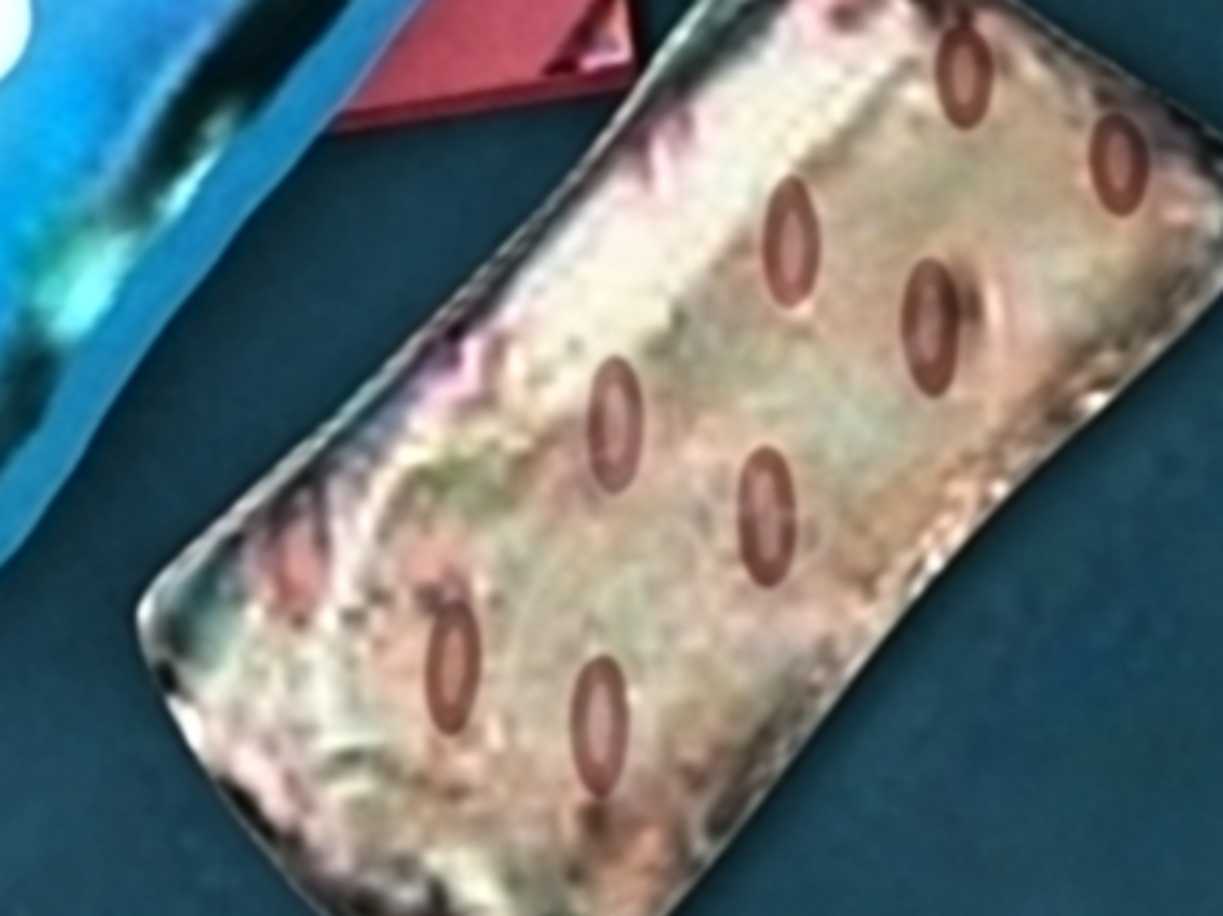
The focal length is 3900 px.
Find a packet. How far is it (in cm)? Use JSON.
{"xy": [400, 638], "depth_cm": 56.2}
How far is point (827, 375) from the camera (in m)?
0.556
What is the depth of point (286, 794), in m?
0.566
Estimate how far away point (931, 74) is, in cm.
56.4
